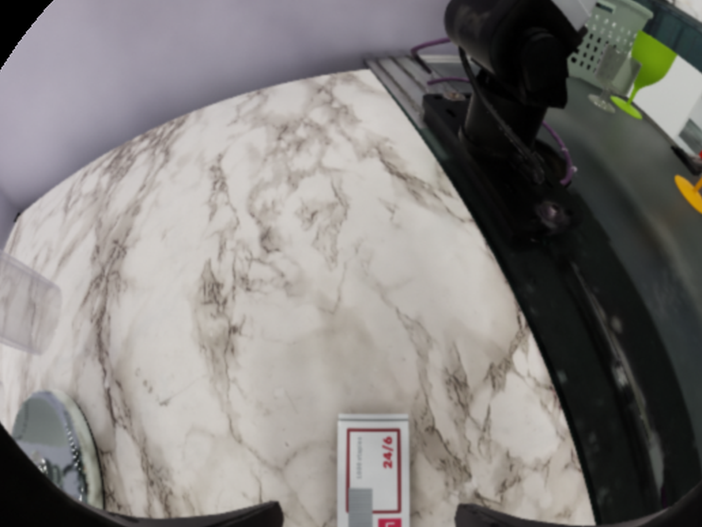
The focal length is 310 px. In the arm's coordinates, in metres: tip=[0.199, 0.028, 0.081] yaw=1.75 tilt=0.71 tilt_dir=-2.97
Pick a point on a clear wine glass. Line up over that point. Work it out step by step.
Clear wine glass: at (34, 330)
Where the gripper would land: (372, 489)
Gap right in the image ≈ -0.212 m
Gap up in the image ≈ 0.056 m
Image right, in the arm's axes = (cos(yaw), sin(yaw)) = (cos(1.75), sin(1.75)) = (-0.178, 0.984)
Image up, in the arm's axes = (-sin(yaw), cos(yaw)) = (-0.984, -0.178)
Move = gap right · image right + gap up · image up = -0.212 · (-0.178, 0.984) + 0.056 · (-0.984, -0.178) = (-0.017, -0.219) m
Goal = tip + move = (0.199, 0.028) + (-0.017, -0.219) = (0.182, -0.191) m
Distance to move = √((-0.017)² + (-0.219)²) = 0.220 m
Lined up before the move (within 0.02 m)? 0.220 ≥ 0.02, so no
